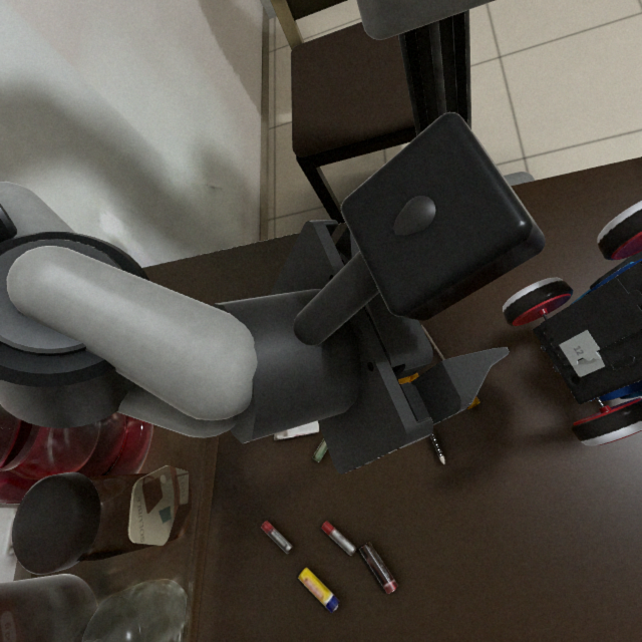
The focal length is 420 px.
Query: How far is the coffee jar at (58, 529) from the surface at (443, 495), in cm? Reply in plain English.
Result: Approximately 37.8 cm.
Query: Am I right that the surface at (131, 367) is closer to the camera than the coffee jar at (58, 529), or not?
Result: yes
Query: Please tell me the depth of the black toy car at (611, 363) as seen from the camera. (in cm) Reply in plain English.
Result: Roughly 26.2 cm.
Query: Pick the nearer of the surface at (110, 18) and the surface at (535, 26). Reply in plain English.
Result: I'd say the surface at (110, 18).
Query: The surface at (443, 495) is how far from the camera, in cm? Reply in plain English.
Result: The camera is 45.8 cm from the surface at (443, 495).
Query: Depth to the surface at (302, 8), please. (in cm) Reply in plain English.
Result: Close to 118.7 cm.
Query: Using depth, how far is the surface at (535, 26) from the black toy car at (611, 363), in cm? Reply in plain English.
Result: It's about 180.8 cm.
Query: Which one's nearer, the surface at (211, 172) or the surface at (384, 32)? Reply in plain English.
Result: The surface at (384, 32) is the nearer one.
